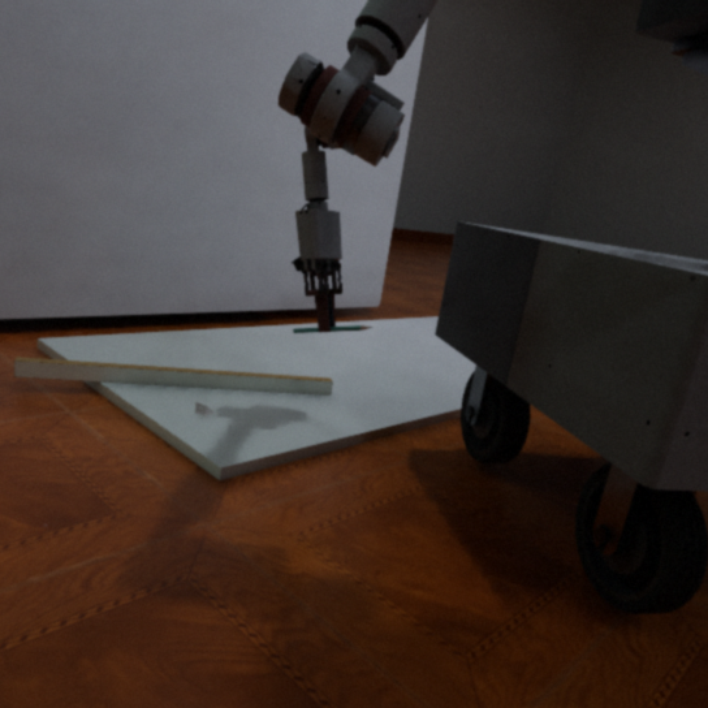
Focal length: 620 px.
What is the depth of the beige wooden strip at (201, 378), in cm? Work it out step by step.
Real size ≈ 56.0 cm
Endpoints: (14, 366), (331, 387)
Size in the image = √((331 − 14)² + (387 − 366)²) = 318 px
Depth = focal length × real size / size in the image = 620 × 56.0 / 318 = 109.2 cm
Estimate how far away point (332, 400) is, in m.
1.204
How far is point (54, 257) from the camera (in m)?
1.371
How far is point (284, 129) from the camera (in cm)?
170.1
